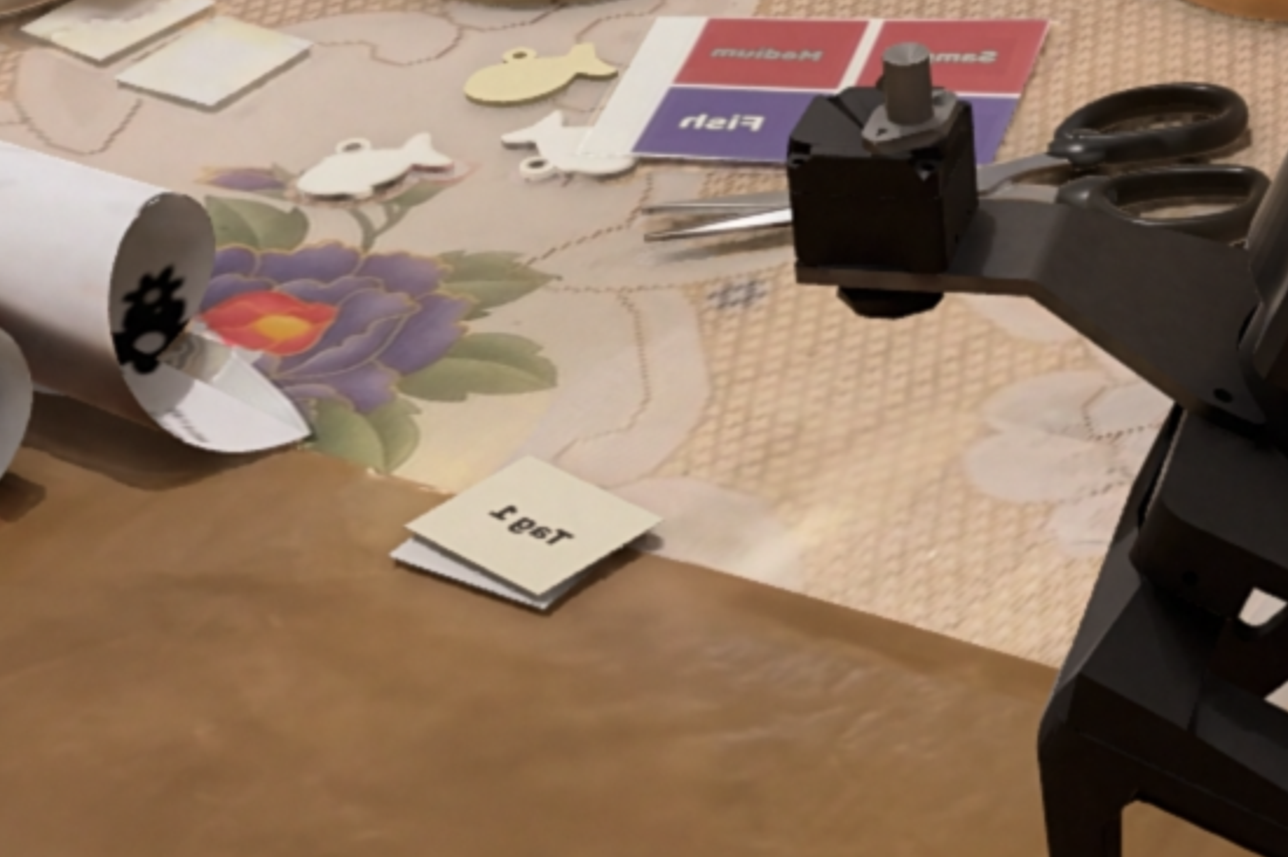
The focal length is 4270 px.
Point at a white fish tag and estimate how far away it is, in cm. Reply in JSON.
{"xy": [329, 176], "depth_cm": 111.4}
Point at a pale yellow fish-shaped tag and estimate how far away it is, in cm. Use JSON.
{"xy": [537, 78], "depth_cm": 115.0}
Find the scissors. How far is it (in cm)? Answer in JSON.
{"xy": [1129, 148], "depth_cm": 107.8}
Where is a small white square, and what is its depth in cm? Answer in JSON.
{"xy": [160, 8], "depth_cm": 121.1}
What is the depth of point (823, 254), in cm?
67.6
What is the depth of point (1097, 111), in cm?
109.2
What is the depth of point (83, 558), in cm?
97.3
